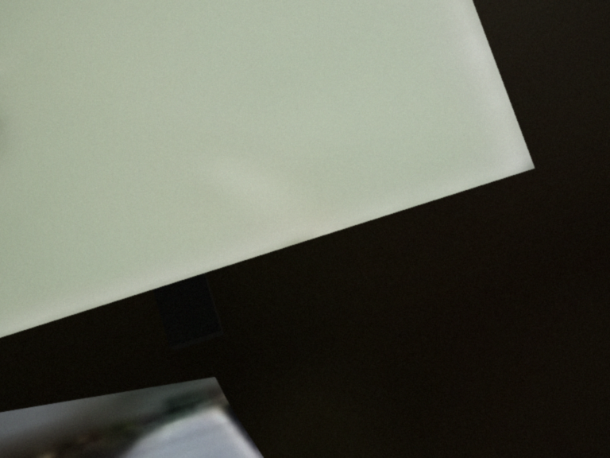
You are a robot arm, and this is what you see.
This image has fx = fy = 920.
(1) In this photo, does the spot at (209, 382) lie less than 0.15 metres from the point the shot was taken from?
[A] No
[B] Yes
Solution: [A] No
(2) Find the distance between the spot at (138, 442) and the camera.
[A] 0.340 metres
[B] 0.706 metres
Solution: [A] 0.340 metres
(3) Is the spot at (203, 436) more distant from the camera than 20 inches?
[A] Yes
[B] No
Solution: [B] No
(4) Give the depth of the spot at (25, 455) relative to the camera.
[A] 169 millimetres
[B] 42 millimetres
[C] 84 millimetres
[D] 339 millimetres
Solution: [D] 339 millimetres
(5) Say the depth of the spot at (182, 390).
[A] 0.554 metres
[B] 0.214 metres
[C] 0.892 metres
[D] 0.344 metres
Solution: [D] 0.344 metres
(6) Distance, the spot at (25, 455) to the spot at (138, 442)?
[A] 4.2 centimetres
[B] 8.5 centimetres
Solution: [A] 4.2 centimetres
